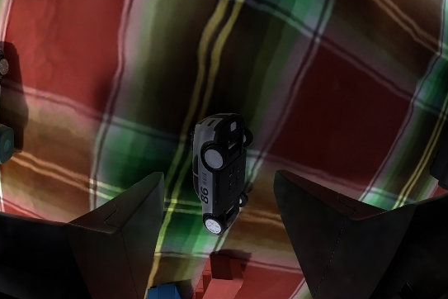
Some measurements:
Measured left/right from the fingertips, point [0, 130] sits 115 mm to the left.
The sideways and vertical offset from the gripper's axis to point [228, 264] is 10 mm to the right and 73 mm down.
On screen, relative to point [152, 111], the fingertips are lower.
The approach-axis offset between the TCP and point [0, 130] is 6 mm.
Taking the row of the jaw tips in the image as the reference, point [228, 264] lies below it.
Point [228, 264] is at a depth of 147 mm.
